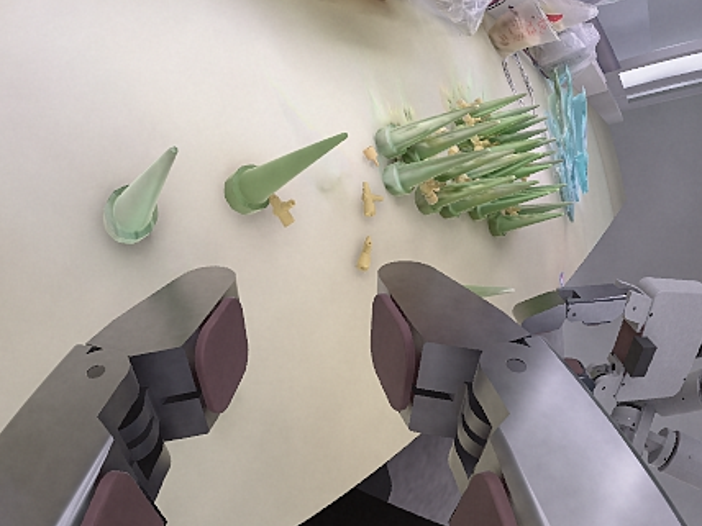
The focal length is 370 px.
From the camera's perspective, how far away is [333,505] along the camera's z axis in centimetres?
69.0

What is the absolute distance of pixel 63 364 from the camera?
6.8cm

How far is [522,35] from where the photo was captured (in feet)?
1.78

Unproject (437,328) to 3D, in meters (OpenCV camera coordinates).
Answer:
(0.022, 0.016, 0.091)

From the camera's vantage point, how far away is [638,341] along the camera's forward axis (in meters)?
0.32

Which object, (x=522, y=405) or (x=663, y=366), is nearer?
(x=522, y=405)

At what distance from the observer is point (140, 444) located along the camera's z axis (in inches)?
2.82

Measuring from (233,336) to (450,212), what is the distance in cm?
30.6

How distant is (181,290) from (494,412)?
3.66 inches

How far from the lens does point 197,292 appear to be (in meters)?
0.10

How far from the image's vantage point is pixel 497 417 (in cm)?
6.6

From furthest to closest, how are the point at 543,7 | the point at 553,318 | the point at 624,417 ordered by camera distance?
the point at 624,417, the point at 543,7, the point at 553,318

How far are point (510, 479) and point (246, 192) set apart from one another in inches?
7.84

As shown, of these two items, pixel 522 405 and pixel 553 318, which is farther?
pixel 553 318

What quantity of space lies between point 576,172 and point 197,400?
929 millimetres

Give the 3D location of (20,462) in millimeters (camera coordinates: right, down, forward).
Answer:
(-60, 37, 41)

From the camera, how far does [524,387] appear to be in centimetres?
6.8
